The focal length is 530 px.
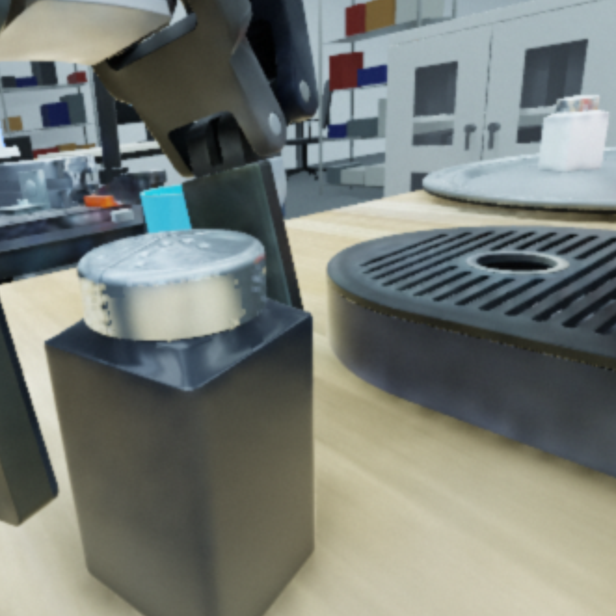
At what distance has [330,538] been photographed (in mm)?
119

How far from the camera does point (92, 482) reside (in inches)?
3.45

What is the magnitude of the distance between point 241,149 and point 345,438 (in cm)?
8.3

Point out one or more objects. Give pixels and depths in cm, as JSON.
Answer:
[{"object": "black pepper shaker", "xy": [198, 386], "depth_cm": 7.0}, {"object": "gray round tray", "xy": [531, 183], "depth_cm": 54.2}, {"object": "white salt shaker", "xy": [577, 116], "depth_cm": 57.1}]

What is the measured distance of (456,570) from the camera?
0.377 feet

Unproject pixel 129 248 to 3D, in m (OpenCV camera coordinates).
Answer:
(-0.030, -0.010, 0.080)

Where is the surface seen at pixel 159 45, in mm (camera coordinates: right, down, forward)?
(-32, -54, 102)

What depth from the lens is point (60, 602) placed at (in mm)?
94

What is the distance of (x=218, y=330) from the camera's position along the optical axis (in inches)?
3.02

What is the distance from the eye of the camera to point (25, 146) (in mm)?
862

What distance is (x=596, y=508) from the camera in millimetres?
136

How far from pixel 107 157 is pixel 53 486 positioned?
2.528 feet

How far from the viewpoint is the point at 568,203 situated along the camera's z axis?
401 millimetres
